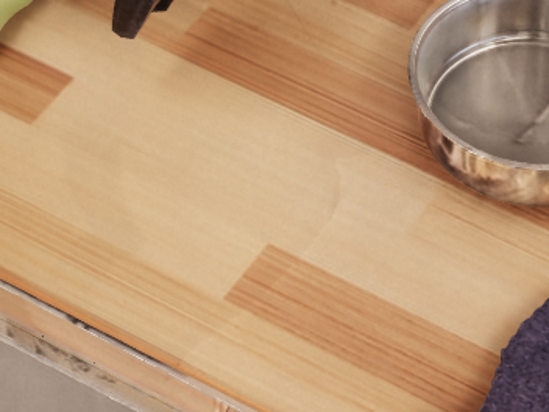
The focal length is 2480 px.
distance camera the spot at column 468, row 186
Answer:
92.2 cm.
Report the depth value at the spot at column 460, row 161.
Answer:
91.4 cm.
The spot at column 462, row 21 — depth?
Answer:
95.6 cm.
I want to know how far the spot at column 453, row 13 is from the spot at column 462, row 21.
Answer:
0.9 cm.
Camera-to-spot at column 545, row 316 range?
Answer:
87.5 cm.
